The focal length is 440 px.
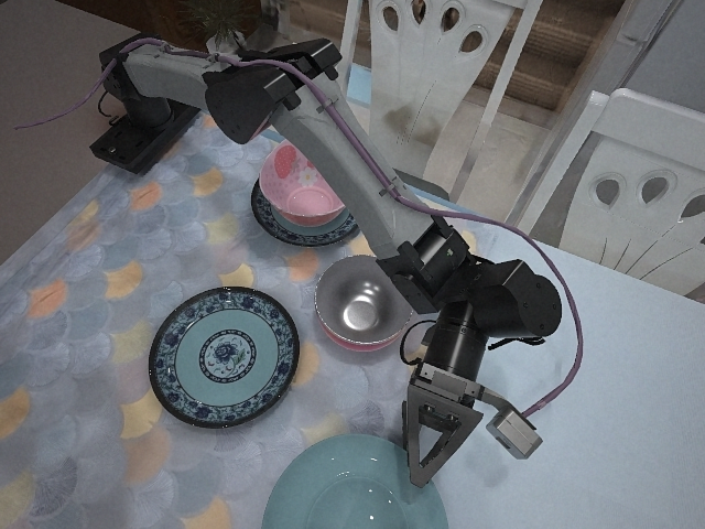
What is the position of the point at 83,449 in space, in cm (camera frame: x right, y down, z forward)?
(-30.1, 20.6, 49.1)

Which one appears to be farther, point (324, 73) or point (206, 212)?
point (206, 212)

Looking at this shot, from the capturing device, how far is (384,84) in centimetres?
102.0

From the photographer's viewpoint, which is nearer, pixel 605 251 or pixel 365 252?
pixel 365 252

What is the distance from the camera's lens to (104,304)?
22.89 inches

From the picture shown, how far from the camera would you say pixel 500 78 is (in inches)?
35.80

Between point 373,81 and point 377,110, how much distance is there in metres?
0.07

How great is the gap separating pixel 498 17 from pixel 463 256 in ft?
2.09

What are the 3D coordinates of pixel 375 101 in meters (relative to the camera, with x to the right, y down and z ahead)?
(0.054, -0.389, 1.054)

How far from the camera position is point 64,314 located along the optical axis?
571 mm

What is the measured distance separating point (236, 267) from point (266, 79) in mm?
308

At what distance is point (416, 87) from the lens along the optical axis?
3.266 ft

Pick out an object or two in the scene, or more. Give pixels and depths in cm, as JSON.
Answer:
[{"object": "blue green plate", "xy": [245, 371], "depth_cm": 54.2}, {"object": "white chair", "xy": [416, 55], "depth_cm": 95.8}]

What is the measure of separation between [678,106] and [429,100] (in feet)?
1.65

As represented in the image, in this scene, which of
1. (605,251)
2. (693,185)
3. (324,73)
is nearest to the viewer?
(324,73)

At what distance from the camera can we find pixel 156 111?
2.190 ft

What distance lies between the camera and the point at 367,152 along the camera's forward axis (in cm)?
41.2

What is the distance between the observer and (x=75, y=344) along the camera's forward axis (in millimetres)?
552
